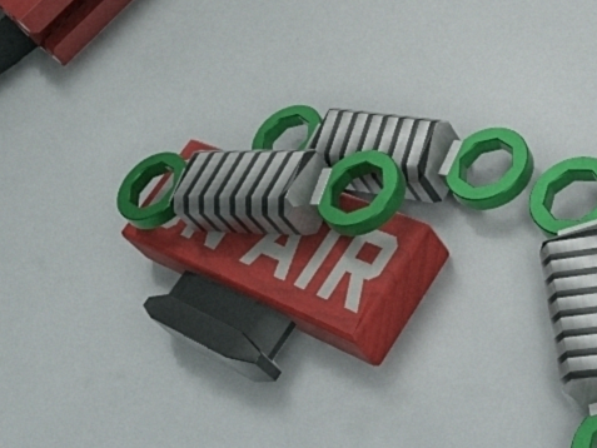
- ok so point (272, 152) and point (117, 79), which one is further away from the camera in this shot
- point (117, 79)
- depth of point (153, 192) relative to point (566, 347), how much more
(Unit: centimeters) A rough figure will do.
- 7 cm
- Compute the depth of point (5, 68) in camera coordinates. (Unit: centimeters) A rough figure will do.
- 34 cm
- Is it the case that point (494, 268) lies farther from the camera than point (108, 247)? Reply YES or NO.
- NO
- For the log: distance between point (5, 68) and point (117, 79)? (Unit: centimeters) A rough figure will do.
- 5 cm
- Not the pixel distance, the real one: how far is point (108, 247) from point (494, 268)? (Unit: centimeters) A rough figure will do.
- 10 cm
